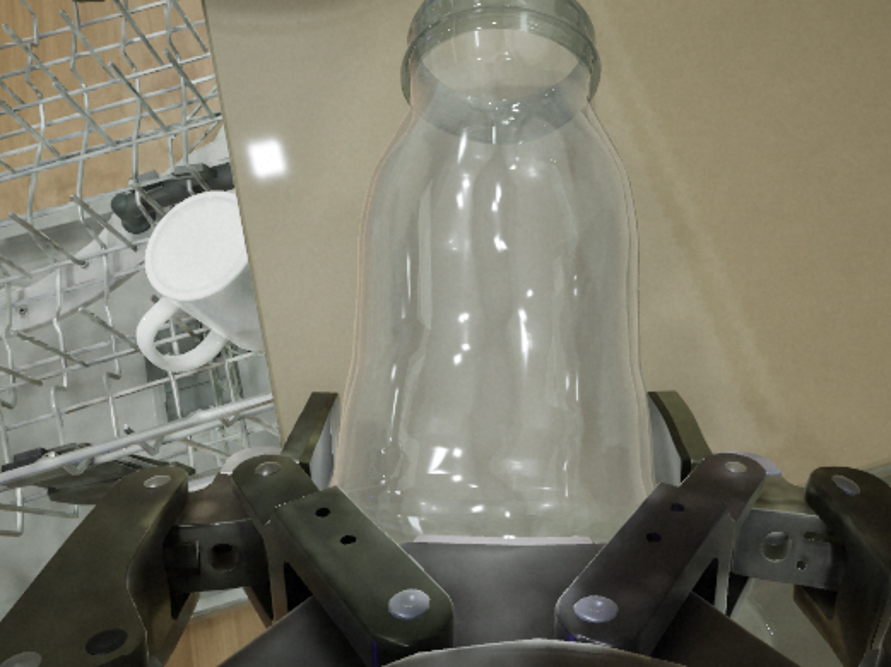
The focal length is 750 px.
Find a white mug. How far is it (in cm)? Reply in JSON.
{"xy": [214, 255], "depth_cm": 48.6}
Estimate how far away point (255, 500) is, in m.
0.135
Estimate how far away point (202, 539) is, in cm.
13.7
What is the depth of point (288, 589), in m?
0.122
